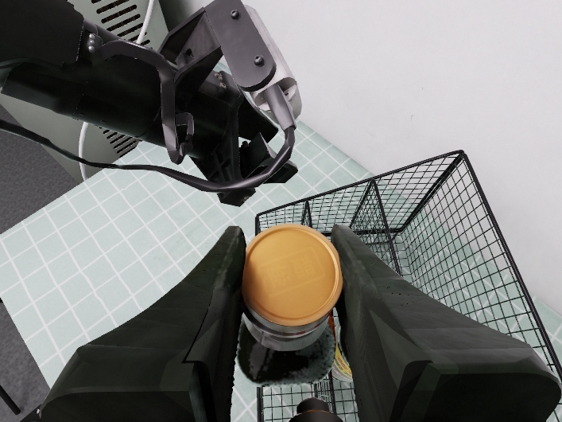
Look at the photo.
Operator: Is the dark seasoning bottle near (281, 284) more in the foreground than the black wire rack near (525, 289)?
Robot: Yes
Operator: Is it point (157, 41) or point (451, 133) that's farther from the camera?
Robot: point (157, 41)
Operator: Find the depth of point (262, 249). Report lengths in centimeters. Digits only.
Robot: 9.9
